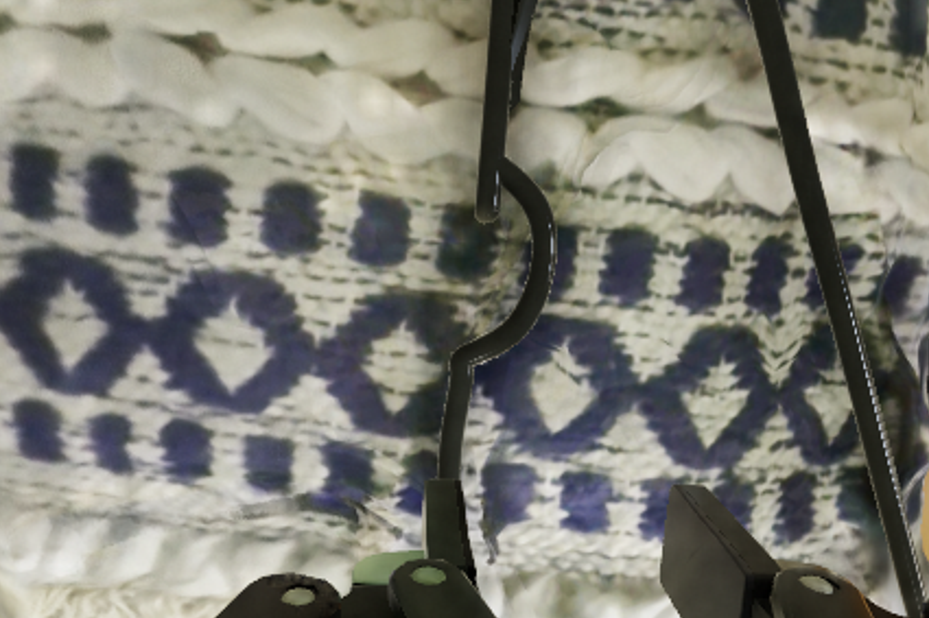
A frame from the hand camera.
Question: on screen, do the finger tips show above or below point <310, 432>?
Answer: The finger tips appear below point <310, 432> in the shot.

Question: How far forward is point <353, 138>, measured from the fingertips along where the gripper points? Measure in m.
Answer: 0.058 meters from the fingertips.

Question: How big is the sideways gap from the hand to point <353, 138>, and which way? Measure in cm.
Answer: 4.4 centimeters to the left, roughly.

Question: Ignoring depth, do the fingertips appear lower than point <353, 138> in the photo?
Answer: Yes.

